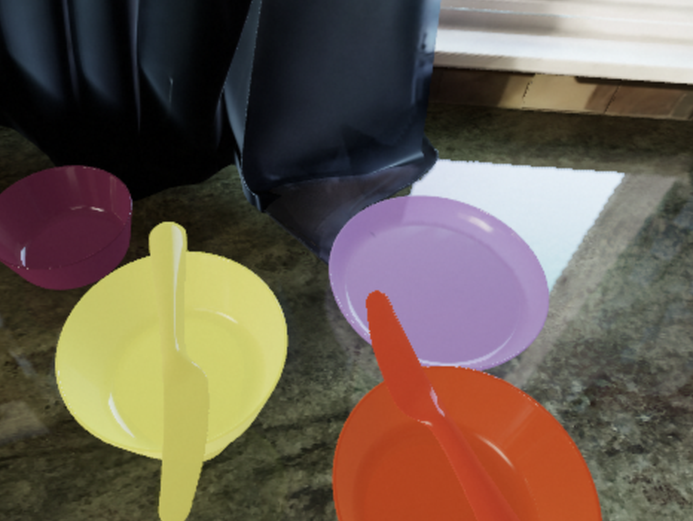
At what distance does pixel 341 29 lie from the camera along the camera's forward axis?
43.9 centimetres

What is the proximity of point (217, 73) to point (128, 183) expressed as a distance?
0.14m

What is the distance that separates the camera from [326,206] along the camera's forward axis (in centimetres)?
53.1

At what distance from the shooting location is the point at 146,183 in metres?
0.53

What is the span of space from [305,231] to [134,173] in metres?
0.18

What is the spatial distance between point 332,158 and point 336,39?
0.374 feet

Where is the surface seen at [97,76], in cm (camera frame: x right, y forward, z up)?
(-25.7, 54.2, 18.9)

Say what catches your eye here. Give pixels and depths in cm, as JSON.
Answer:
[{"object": "purple bowl", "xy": [58, 227], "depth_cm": 49.2}, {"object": "yellow utensil", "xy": [195, 396], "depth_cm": 26.3}]

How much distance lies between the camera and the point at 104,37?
497mm

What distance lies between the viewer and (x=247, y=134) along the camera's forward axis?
488 mm

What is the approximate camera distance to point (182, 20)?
49.8 centimetres

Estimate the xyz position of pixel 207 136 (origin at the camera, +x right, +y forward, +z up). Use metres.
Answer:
(-0.143, 0.542, 0.126)

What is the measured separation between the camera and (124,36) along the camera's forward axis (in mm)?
485

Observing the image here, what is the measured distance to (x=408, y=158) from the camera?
56.7cm

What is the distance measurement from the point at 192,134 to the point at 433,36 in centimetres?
25.3
